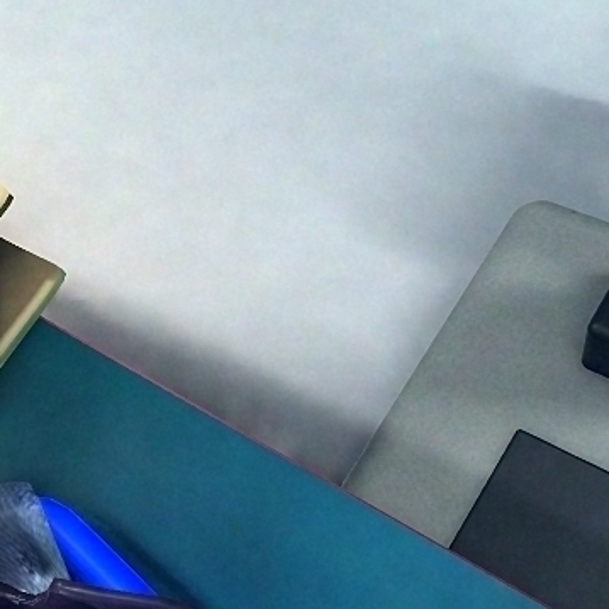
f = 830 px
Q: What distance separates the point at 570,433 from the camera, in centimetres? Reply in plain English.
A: Measured from the camera, the point at 570,433 is 83.7 cm away.
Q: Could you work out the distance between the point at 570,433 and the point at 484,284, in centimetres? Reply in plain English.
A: Between the point at 570,433 and the point at 484,284, the distance is 19.9 cm.
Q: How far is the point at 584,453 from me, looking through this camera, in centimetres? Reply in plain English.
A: Seen from the camera, the point at 584,453 lies at a depth of 82.4 cm.
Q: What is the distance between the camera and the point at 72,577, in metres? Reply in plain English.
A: The range from the camera to the point at 72,577 is 0.270 m.
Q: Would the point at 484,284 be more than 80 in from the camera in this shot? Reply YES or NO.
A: NO.
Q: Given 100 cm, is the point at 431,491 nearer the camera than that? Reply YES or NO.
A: YES.
